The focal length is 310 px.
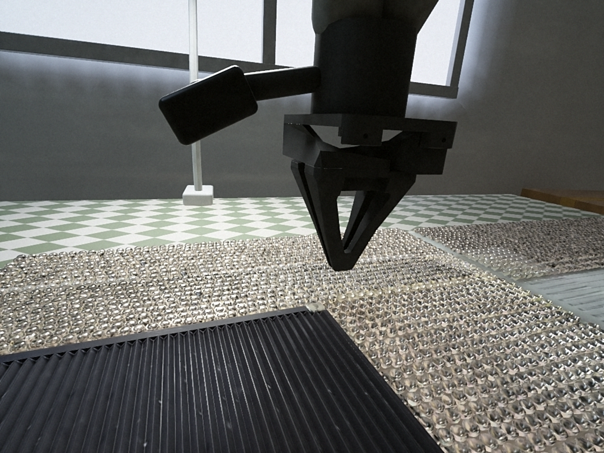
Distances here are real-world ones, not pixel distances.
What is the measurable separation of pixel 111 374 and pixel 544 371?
216mm

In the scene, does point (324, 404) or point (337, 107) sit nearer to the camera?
point (324, 404)

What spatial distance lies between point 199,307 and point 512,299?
23.1 cm

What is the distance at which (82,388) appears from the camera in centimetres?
13.2

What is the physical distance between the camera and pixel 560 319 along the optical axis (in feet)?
0.730

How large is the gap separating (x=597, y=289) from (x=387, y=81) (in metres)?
0.274

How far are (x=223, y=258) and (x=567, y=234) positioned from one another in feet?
1.466

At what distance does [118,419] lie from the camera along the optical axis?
0.396ft

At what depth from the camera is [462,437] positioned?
0.420ft

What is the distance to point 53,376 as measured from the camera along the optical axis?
5.44 inches

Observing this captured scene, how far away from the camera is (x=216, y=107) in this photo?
5.68 inches

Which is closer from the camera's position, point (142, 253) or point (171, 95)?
point (171, 95)

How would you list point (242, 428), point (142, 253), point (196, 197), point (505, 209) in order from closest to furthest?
1. point (242, 428)
2. point (142, 253)
3. point (196, 197)
4. point (505, 209)

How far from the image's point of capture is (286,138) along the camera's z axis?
21.5cm

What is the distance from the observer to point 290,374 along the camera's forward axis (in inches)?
5.79

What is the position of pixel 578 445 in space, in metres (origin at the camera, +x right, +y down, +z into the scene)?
(0.111, 0.088, 0.125)

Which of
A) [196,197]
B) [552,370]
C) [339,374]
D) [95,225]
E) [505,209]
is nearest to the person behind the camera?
[339,374]

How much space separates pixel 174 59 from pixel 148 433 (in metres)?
0.963

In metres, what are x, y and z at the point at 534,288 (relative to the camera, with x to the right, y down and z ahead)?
(0.199, 0.053, 0.267)

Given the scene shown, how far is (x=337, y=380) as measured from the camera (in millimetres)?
145

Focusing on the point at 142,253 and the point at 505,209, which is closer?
the point at 142,253

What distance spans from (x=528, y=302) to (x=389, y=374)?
150 millimetres

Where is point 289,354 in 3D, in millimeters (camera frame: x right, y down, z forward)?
(-6, 66, 160)
